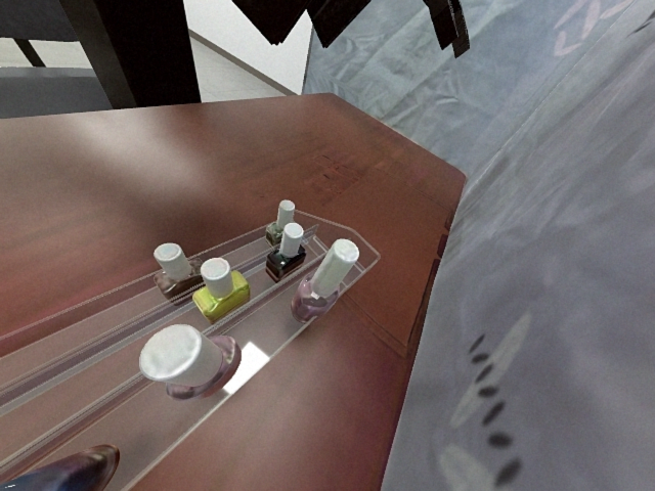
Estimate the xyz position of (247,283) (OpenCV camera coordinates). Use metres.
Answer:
(-0.064, 0.030, 0.150)

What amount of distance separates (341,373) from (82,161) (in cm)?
41.3

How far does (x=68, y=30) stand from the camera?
702 millimetres

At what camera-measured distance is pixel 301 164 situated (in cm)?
39.2

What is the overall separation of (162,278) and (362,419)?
21.6 centimetres

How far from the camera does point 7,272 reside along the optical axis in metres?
0.162

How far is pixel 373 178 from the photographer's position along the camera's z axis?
44.8 centimetres

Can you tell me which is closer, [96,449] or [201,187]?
[96,449]

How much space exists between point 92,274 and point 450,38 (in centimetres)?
61.0

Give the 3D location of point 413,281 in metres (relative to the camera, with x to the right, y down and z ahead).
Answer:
(0.135, 0.057, 0.296)

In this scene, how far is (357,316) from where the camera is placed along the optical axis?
0.234m

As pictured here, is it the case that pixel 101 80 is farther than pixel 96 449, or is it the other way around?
pixel 101 80

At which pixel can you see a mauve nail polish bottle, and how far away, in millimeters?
(318, 305), 125 millimeters

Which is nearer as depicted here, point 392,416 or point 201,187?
point 392,416

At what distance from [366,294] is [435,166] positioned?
0.572 m

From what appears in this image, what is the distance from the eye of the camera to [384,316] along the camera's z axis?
245mm

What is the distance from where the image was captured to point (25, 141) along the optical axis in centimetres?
23.7

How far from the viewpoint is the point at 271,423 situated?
6.17 inches
